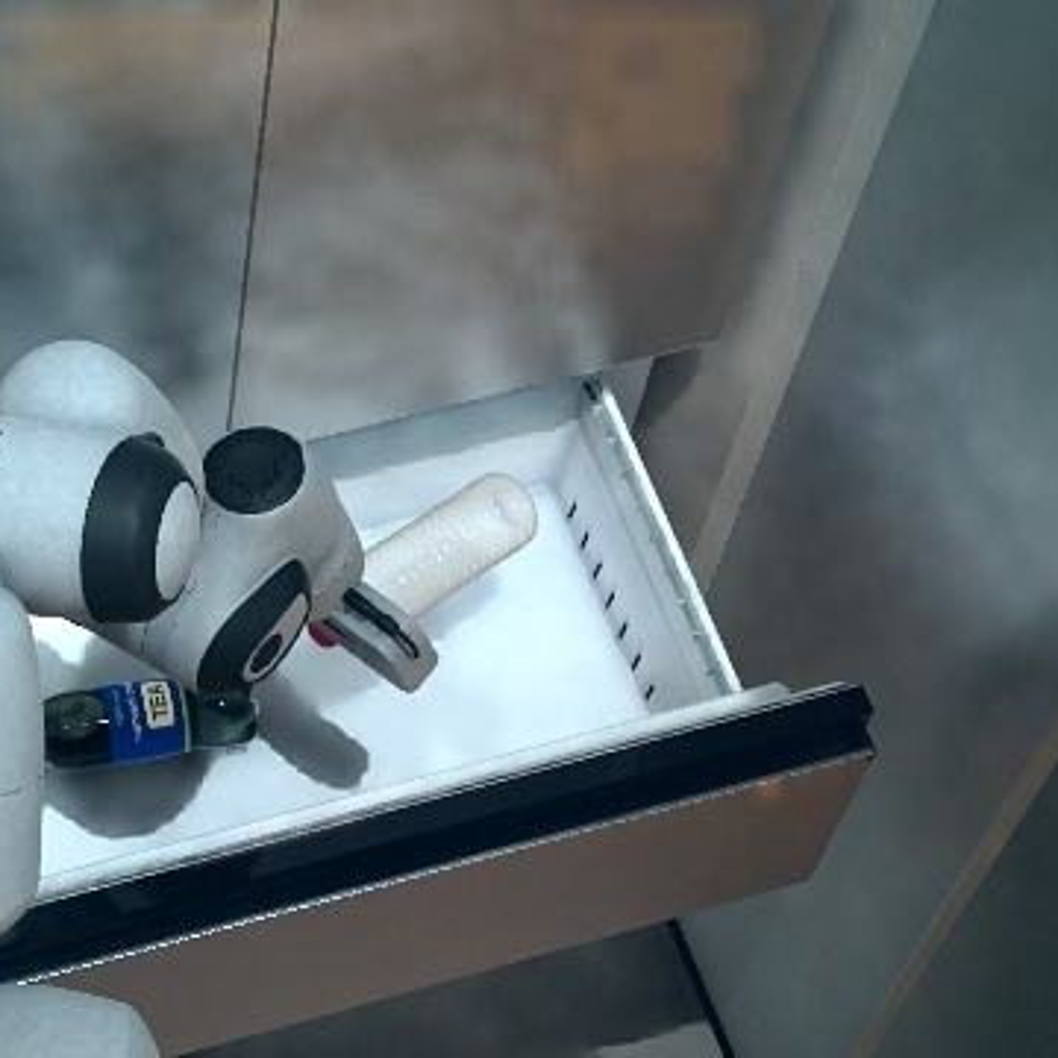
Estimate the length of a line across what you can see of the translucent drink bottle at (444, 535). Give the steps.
Actual size ~ 6.1 cm
Edges: (428, 511), (473, 578)
Size in pixels = sqrt((473 - 428)**2 + (578 - 511)**2) = 81 px
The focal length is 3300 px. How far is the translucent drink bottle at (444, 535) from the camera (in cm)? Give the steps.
Depth = focal length * actual size / size in pixels = 3300 * 6.1 / 81 = 248.5 cm
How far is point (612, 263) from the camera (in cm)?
241.5
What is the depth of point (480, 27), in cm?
210.6
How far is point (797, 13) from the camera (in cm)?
220.4
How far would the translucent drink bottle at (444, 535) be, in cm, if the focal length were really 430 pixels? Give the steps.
Depth = focal length * actual size / size in pixels = 430 * 6.1 / 81 = 32.4 cm
